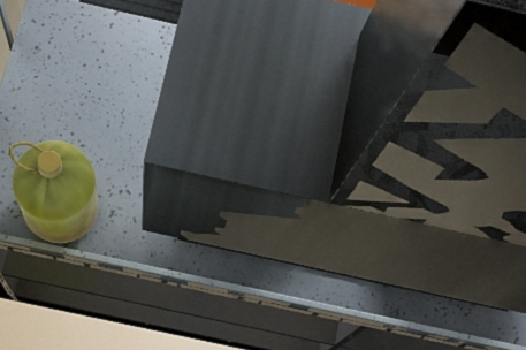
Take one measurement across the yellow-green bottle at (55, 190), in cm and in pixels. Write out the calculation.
Actual size ≈ 16.4 cm
Endpoints: (13, 194), (96, 188)
Apparent size = sqrt((96 - 13)^2 + (194 - 188)^2) = 83 px
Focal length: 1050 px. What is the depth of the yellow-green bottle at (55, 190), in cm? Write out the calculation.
Distance from the camera = focal length * actual size / apparent size = 1050 * 16.4 / 83 = 207.5 cm
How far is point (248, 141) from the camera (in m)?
1.578
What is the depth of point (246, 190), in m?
2.007
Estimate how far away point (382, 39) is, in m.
1.376
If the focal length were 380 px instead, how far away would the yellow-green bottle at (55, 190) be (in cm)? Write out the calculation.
Distance from the camera = focal length * actual size / apparent size = 380 * 16.4 / 83 = 75.1 cm
